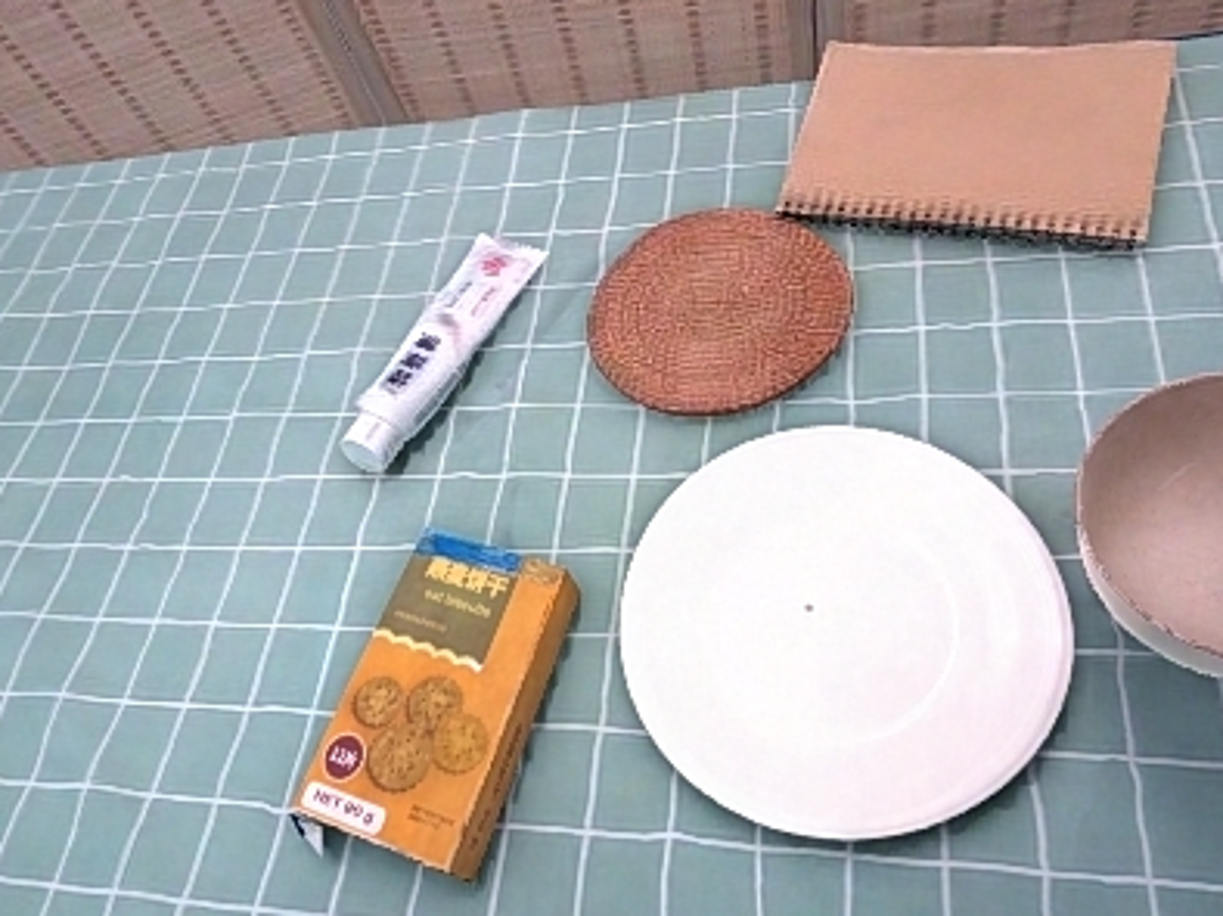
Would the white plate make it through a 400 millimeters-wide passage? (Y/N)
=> Y
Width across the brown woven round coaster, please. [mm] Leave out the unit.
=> 157
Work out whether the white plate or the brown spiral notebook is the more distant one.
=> brown spiral notebook
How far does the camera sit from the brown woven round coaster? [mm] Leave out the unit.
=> 541
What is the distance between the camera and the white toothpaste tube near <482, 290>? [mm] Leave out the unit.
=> 569
